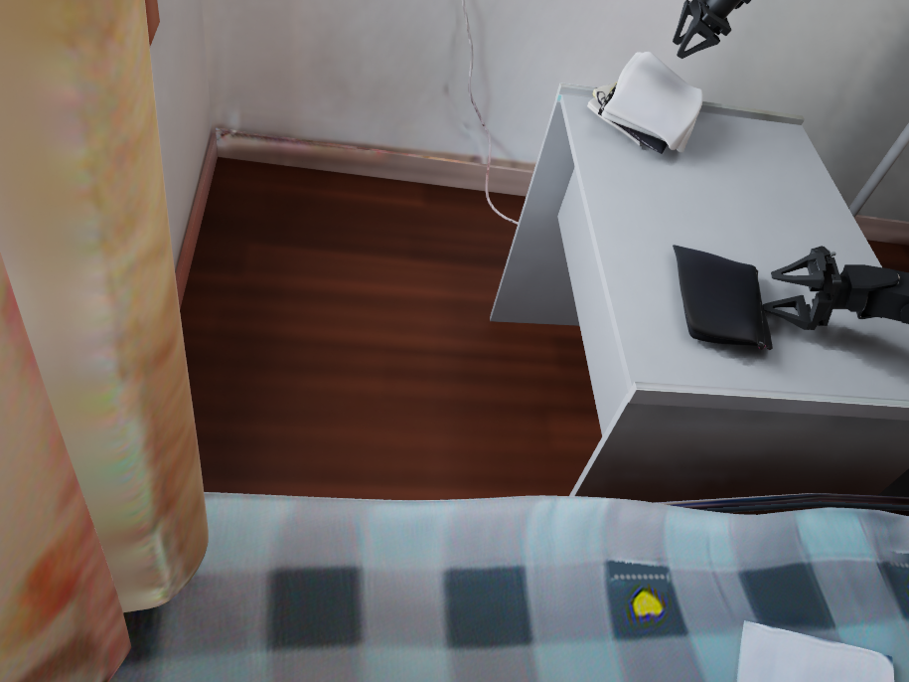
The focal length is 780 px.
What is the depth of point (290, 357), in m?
1.98
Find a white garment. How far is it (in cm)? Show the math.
Position in the image: (641, 88)
Edge pixels: (618, 80), (696, 117)
Span in the image = √((696 - 618)² + (117 - 80)²) = 86 px
Real span ≈ 17.5 cm
Depth = focal length × real span / span in the image = 780 × 17.5 / 86 = 158.7 cm
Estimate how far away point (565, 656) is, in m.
1.00
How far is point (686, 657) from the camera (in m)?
1.04
